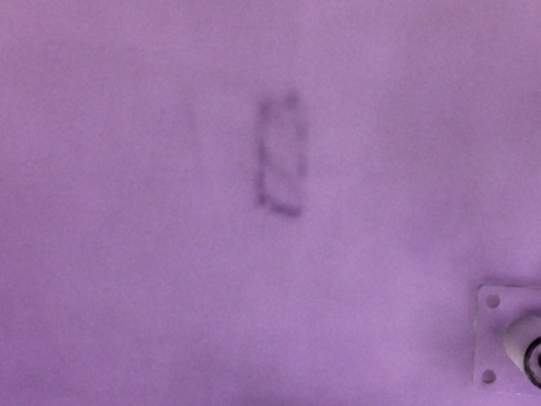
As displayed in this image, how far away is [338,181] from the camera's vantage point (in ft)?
0.439

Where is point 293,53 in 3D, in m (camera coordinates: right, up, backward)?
(0.004, 0.025, -0.133)

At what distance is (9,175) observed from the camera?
0.139m

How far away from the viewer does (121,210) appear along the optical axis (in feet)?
0.450

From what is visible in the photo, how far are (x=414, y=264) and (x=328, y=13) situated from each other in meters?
0.044

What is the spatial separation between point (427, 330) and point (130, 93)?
0.209 feet

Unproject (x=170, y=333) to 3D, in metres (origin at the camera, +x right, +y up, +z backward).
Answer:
(-0.017, -0.022, -0.137)

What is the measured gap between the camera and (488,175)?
0.431 ft

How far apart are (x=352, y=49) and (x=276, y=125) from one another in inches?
0.70

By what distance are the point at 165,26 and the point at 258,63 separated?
17 millimetres

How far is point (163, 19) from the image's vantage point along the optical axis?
135 millimetres

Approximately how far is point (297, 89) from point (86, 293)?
1.95 inches

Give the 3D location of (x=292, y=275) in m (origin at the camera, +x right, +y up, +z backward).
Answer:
(0.004, -0.012, -0.135)

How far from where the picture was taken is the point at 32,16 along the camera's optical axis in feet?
0.450

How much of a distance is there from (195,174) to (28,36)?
0.037m

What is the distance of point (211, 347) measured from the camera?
5.38 inches

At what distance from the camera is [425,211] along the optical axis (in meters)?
0.133

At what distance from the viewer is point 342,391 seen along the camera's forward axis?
135mm
